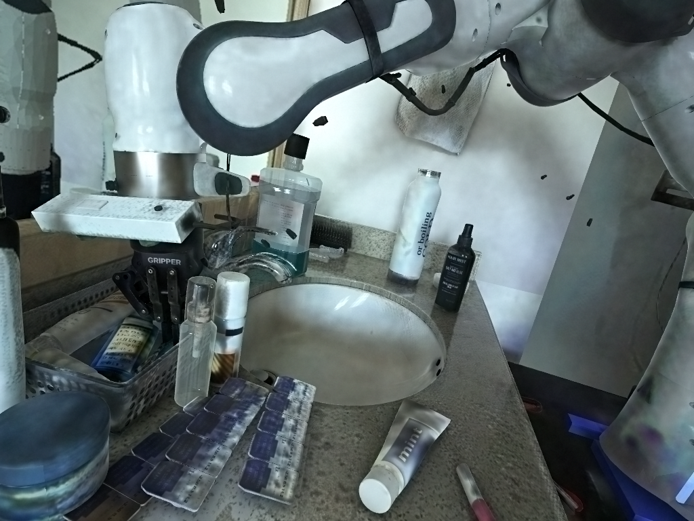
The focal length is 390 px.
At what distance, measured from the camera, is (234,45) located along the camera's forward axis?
0.288 metres

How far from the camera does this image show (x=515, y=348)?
3.455 feet

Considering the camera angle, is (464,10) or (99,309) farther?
(99,309)

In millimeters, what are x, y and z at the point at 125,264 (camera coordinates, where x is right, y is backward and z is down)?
(-297, -518, 6)

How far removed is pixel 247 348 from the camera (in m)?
0.722

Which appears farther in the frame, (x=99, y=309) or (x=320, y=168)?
(x=320, y=168)

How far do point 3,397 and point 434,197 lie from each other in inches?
28.63

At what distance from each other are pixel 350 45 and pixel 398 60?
0.156ft

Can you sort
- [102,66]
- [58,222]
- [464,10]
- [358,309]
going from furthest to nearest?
[358,309]
[102,66]
[464,10]
[58,222]

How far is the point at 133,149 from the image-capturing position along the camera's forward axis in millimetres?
363

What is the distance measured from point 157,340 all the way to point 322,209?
0.660 metres

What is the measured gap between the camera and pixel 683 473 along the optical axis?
46.4cm

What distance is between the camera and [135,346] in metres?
0.408

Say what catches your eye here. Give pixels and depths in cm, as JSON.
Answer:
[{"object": "blue white pack", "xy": [278, 466], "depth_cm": 32.1}, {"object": "small clear bottle", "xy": [197, 374], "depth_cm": 37.6}, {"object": "black spray bottle", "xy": [455, 291], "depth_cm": 74.8}]

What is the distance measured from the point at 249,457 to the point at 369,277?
1.873ft

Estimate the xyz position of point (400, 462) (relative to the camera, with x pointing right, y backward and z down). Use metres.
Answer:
(0.047, -0.335, 0.175)

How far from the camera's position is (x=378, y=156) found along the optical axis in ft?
3.303

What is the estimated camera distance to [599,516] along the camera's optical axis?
1.566ft
